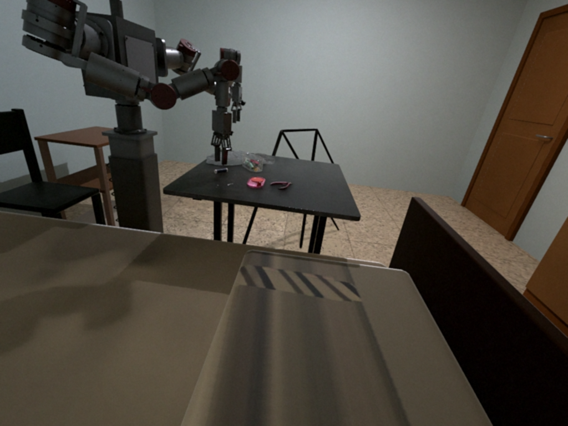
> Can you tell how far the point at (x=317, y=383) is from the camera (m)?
0.526
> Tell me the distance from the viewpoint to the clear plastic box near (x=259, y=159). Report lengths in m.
1.302
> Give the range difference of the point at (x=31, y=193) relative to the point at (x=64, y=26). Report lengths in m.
0.806
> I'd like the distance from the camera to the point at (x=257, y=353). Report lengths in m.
0.571
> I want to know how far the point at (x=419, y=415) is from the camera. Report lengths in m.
0.494
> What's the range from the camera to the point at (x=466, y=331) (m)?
0.646
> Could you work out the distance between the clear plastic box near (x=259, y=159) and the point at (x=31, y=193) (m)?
1.315
